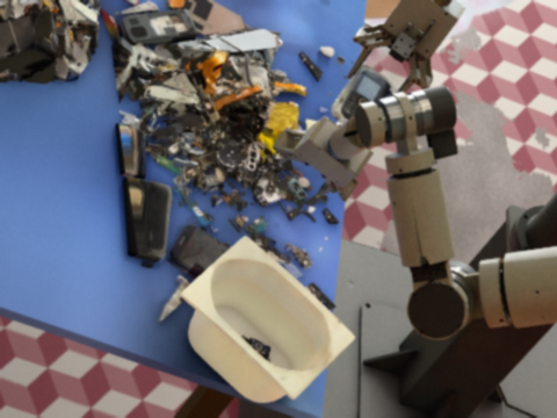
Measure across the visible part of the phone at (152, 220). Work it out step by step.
Real size ~ 6.5 cm
Edges: (124, 218), (169, 222)
Size in pixels = sqrt((169 - 124)**2 + (222 - 218)**2) = 45 px
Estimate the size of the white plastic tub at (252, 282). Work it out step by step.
Real size ~ 20.3 cm
Edges: (203, 271), (311, 380)
Size in pixels = sqrt((311 - 203)**2 + (380 - 271)**2) = 153 px
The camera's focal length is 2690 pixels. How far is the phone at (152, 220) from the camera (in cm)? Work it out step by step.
Depth = focal length * real size / size in pixels = 2690 * 6.5 / 45 = 388.6 cm
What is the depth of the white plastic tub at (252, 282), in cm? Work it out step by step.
Depth = focal length * real size / size in pixels = 2690 * 20.3 / 153 = 356.9 cm
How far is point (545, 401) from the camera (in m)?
4.47
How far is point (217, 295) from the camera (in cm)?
362.2
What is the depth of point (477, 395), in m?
4.29
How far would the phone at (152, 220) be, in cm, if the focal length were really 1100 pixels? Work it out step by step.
Depth = focal length * real size / size in pixels = 1100 * 6.5 / 45 = 158.9 cm
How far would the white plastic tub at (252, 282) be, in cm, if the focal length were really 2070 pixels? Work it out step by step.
Depth = focal length * real size / size in pixels = 2070 * 20.3 / 153 = 274.6 cm
